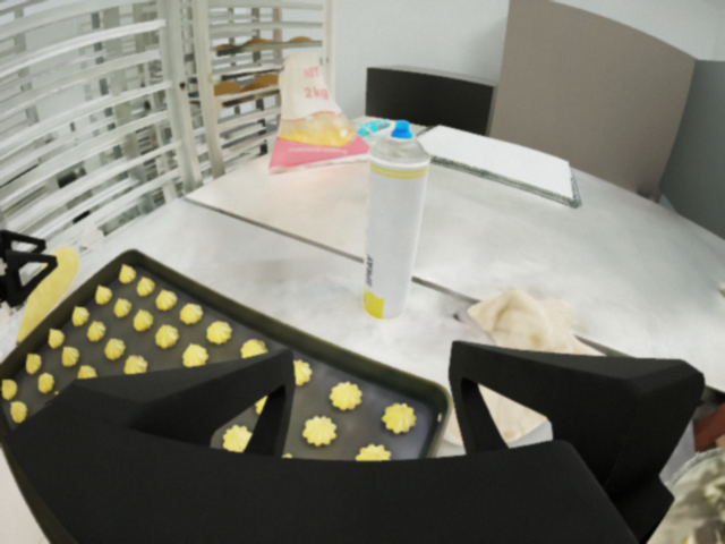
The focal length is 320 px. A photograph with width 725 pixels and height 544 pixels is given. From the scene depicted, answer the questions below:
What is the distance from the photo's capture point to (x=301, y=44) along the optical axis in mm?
944

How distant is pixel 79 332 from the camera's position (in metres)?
0.373

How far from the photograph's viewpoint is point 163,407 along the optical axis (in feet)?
0.114

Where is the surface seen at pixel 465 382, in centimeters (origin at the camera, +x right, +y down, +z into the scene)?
(3.1, 3.4, 9.1)

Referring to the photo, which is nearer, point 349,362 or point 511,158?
point 349,362

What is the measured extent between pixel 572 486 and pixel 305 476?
0.024 m

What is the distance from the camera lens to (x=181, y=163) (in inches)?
28.79

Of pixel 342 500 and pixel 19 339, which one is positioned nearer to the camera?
pixel 342 500

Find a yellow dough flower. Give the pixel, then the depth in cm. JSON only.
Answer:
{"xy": [340, 396], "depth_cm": 32.8}

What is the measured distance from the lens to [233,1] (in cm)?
64.4

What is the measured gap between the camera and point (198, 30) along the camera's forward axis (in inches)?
23.22

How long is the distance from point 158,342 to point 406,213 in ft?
1.189

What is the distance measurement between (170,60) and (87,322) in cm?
61.7

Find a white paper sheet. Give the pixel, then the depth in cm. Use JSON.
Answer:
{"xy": [518, 161], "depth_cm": 94.8}

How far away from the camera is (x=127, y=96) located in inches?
20.23

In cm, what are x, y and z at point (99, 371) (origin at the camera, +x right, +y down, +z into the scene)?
(-36.7, 13.8, 33.0)

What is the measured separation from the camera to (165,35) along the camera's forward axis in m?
0.518

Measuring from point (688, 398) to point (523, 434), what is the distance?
0.356 m

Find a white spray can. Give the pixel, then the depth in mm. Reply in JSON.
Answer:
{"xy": [397, 241], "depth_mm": 358}

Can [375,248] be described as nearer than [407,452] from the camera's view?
No

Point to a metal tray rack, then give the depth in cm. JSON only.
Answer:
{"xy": [168, 33], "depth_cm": 51.8}
